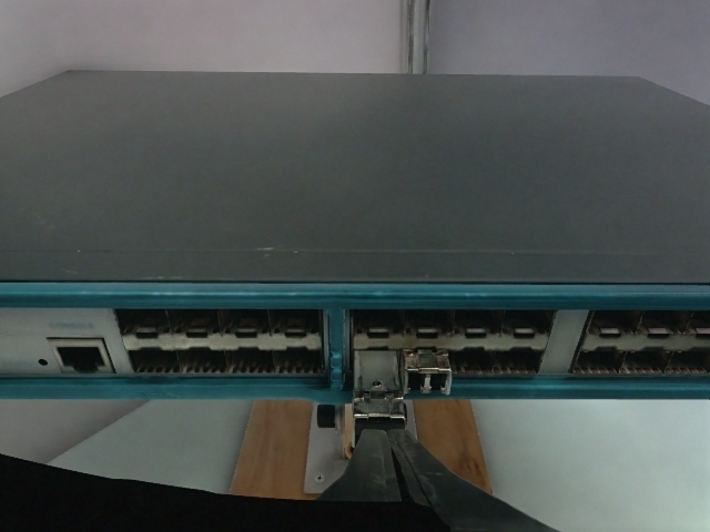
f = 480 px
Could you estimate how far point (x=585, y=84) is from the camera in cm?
35
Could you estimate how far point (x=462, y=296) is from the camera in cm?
13
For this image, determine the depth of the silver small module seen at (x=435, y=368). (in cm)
14
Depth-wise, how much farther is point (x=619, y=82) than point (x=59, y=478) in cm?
34
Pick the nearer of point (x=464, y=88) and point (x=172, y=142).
point (x=172, y=142)
